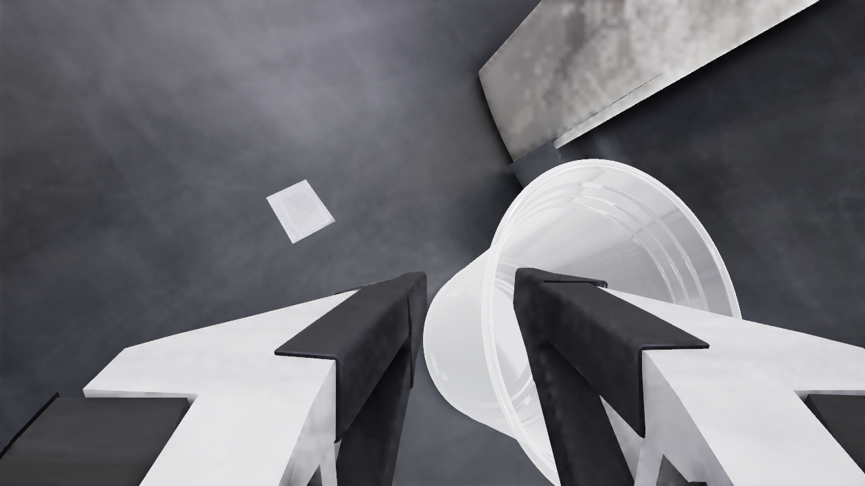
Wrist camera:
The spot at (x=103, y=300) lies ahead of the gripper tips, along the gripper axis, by 0.022m.
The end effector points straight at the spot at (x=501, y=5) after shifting 0.023m right and 0.066m up.
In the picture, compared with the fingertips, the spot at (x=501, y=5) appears higher.
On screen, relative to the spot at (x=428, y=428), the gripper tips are higher.
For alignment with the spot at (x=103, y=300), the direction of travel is left.
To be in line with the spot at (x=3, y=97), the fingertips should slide 0.132m left.
